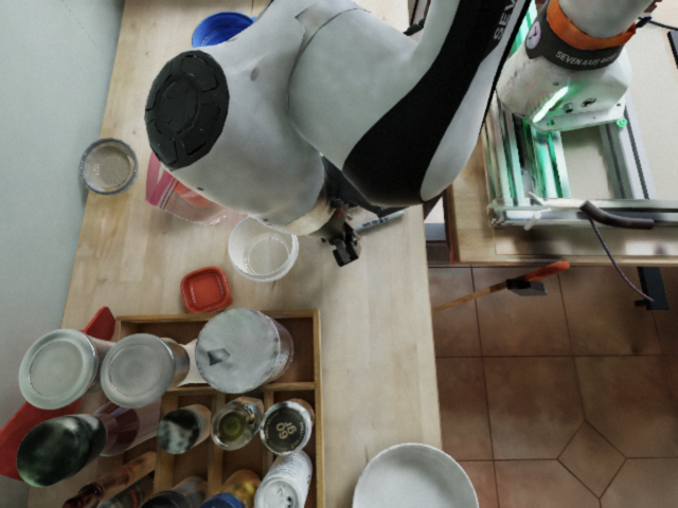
In the depth comparison of the spot at [416, 118] and the grinder at [127, 364], the closer one is the spot at [416, 118].
In the depth comparison of the spot at [230, 48] and the spot at [210, 378], the closer one is the spot at [230, 48].
In the depth comparison of the red lid at [196, 296] and the spot at [483, 24], the closer one is the spot at [483, 24].
In the depth comparison of the spot at [358, 174] and the spot at [295, 483], the closer one is the spot at [358, 174].
distance from the grinder at [127, 364] to the spot at [416, 118] is roughly 30.8 centimetres
